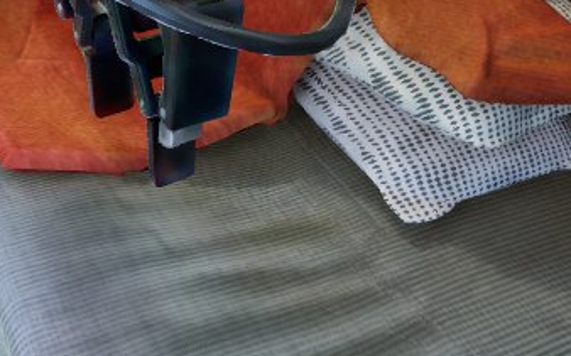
**Question:** Looking at this photo, what's the depth of point 369,127? (in centimeters)
**Answer:** 69.8

**Question:** How far is point 286,154 away from point 369,127? (in centimeters)
**Answer:** 9.8

**Question:** Which one's further back, point 489,172 or point 115,34?
**Answer:** point 489,172

**Question:** how far between point 115,34 and point 169,323
(in centimeters)
**Answer:** 29.1

**Question:** Could you estimate how far point 286,154 is from the camera? (in centimeters)
**Answer:** 75.8

**Question:** Could you work out the distance between point 259,257 and point 507,277? (in centimeters)
**Answer:** 20.5

